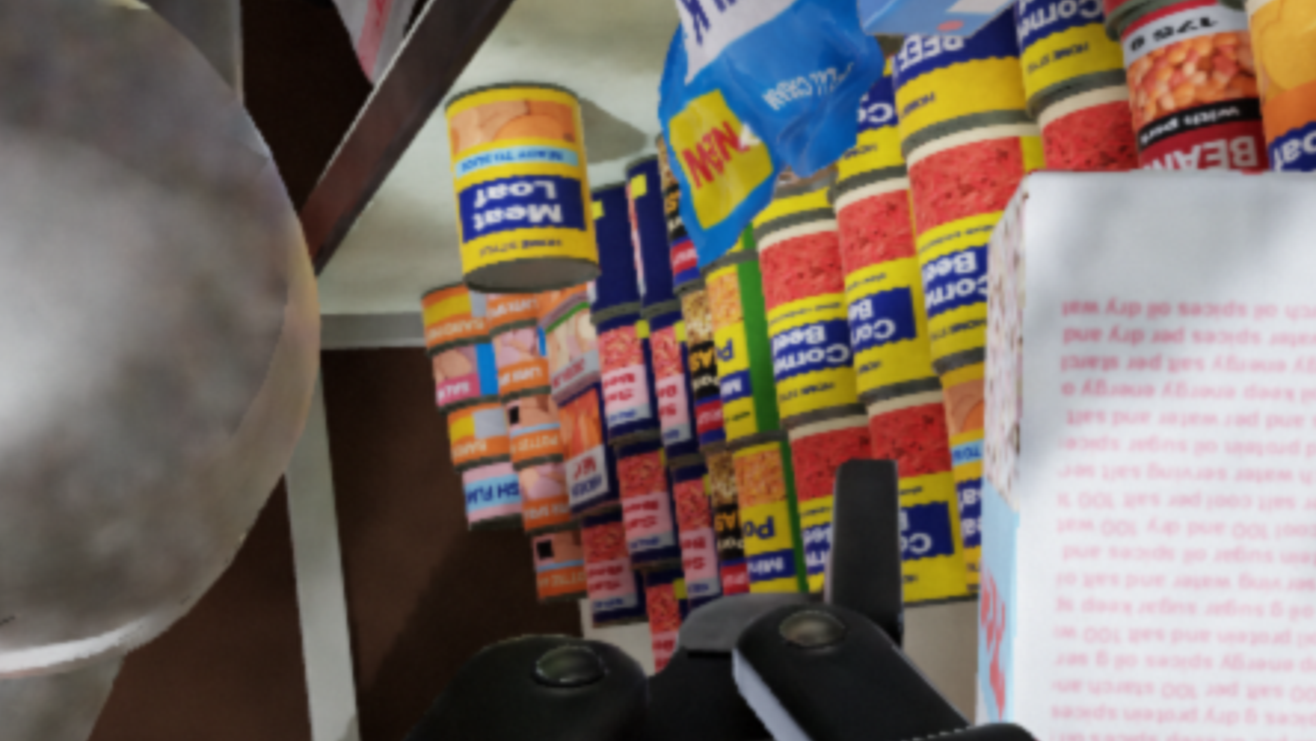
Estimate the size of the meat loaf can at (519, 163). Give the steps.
Real span ≈ 10.7 cm
Endpoints: (511, 83), (533, 293)
Span in pixels = √((533 - 511)² + (293 - 83)²) = 211 px
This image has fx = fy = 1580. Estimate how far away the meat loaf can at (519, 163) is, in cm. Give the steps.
Depth = focal length · real span / span in pixels = 1580 · 10.7 / 211 = 80.1 cm
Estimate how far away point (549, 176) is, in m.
0.742
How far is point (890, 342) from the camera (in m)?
0.647
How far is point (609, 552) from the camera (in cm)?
97.5
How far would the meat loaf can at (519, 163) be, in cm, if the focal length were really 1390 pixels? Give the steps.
Depth = focal length · real span / span in pixels = 1390 · 10.7 / 211 = 70.5 cm
